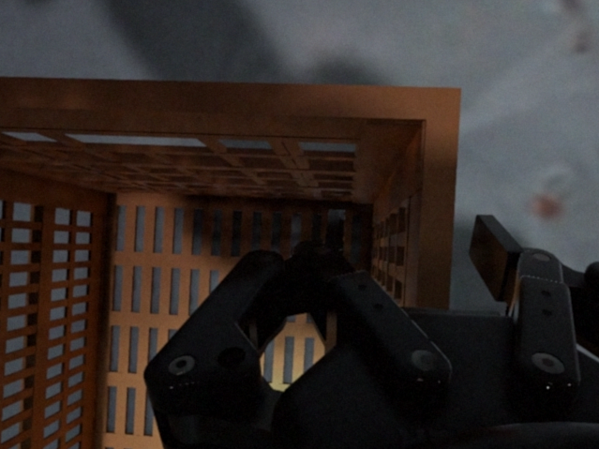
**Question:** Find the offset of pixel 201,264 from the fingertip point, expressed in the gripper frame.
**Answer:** 193 millimeters left, 145 millimeters down, 202 millimeters forward.

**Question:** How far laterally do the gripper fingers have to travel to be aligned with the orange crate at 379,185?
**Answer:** 3 millimeters left.

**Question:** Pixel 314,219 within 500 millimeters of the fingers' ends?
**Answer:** Yes.

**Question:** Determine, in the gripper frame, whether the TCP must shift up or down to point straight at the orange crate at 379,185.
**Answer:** Down.

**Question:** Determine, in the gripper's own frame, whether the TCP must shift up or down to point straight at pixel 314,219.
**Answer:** Down.

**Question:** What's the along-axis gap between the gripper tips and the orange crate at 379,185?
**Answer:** 128 millimeters.

